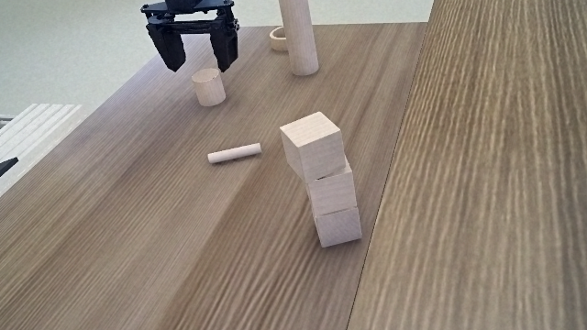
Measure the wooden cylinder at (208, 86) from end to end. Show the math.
Physical size ≈ 4.0 cm
Endpoints: (203, 69), (215, 105)
Size in the image = √((215 − 203)² + (105 − 69)²) = 38 px
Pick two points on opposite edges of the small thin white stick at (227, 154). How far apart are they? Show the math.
Physical size ≈ 4.8 cm
Endpoints: (208, 159), (260, 147)
Size in the image = √((260 − 208)² + (159 − 147)²) = 53 px
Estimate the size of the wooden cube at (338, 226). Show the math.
Physical size ≈ 3.0 cm
Endpoints: (317, 230), (360, 223)
Size in the image = √((360 − 317)² + (230 − 223)²) = 44 px
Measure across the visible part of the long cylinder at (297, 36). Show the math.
Physical size ≈ 2.9 cm
Endpoints: (286, 39), (313, 33)
Size in the image = √((313 − 286)² + (39 − 33)²) = 28 px
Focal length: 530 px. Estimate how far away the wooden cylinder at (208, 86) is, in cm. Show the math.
Distance from the camera = focal length × physical size ÷ size in the image = 530 × 4.0 ÷ 38 = 55.8 cm
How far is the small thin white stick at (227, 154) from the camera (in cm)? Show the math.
Distance from the camera = focal length × physical size ÷ size in the image = 530 × 4.8 ÷ 53 = 48.0 cm
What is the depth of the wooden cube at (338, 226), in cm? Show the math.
Distance from the camera = focal length × physical size ÷ size in the image = 530 × 3.0 ÷ 44 = 36.1 cm
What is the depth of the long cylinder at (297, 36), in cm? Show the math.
Distance from the camera = focal length × physical size ÷ size in the image = 530 × 2.9 ÷ 28 = 54.9 cm
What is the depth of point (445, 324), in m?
0.16
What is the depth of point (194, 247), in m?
0.40
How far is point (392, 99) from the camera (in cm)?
51.3
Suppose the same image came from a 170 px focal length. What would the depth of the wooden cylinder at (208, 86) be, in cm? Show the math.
Distance from the camera = focal length × physical size ÷ size in the image = 170 × 4.0 ÷ 38 = 17.9 cm
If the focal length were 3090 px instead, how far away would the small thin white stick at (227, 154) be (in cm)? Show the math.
Distance from the camera = focal length × physical size ÷ size in the image = 3090 × 4.8 ÷ 53 = 279.8 cm
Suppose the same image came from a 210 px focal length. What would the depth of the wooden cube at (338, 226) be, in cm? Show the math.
Distance from the camera = focal length × physical size ÷ size in the image = 210 × 3.0 ÷ 44 = 14.3 cm
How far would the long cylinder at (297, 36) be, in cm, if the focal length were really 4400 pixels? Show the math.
Distance from the camera = focal length × physical size ÷ size in the image = 4400 × 2.9 ÷ 28 = 455.7 cm
